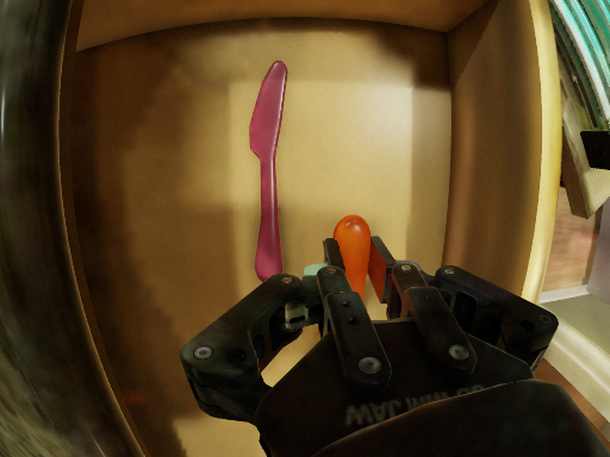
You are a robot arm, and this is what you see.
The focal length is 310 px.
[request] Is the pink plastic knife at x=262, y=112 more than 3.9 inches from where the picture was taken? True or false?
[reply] true
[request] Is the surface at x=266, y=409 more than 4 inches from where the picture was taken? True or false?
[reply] false
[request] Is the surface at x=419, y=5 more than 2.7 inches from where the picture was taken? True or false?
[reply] true
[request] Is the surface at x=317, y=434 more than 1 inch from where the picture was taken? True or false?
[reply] true
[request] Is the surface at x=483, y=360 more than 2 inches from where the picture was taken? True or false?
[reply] true
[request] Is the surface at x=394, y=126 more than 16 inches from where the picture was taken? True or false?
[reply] false
